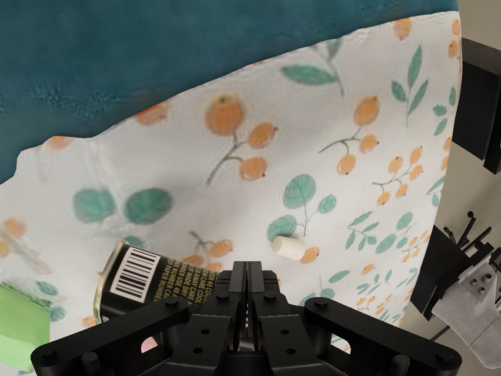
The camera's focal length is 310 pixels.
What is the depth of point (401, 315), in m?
0.606
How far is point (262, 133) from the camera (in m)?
0.217
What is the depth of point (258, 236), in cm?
27.6
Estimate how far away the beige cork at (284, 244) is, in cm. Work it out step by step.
Physical size ≈ 3.1 cm
Edges: (273, 241), (304, 252)
Size in the image = √((304 − 273)² + (252 − 241)²) = 33 px
Depth = focal length × physical size ÷ size in the image = 310 × 3.1 ÷ 33 = 29.1 cm
